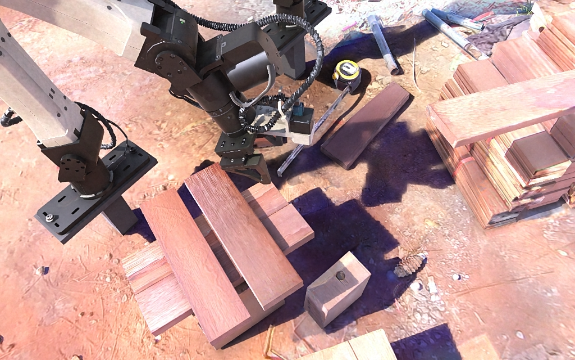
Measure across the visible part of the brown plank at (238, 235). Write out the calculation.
Real size ≈ 6.5 cm
Edges: (223, 245), (261, 222)
Size in pixels = sqrt((261 - 223)^2 + (245 - 222)^2) = 44 px
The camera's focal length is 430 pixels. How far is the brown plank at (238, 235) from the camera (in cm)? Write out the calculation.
Distance from the camera = focal length * real size / size in pixels = 430 * 6.5 / 44 = 63.5 cm
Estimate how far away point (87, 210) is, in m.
0.726
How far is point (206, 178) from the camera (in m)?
0.708
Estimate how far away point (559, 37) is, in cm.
76.5
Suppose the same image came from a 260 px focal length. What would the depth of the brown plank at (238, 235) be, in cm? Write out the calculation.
Distance from the camera = focal length * real size / size in pixels = 260 * 6.5 / 44 = 38.4 cm
